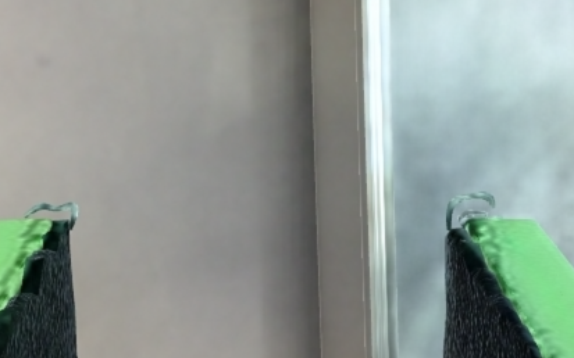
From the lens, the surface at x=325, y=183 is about 0.18 meters away.
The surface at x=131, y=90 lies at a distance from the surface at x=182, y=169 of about 0.02 meters.
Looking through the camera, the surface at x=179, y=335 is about 0.19 meters away.
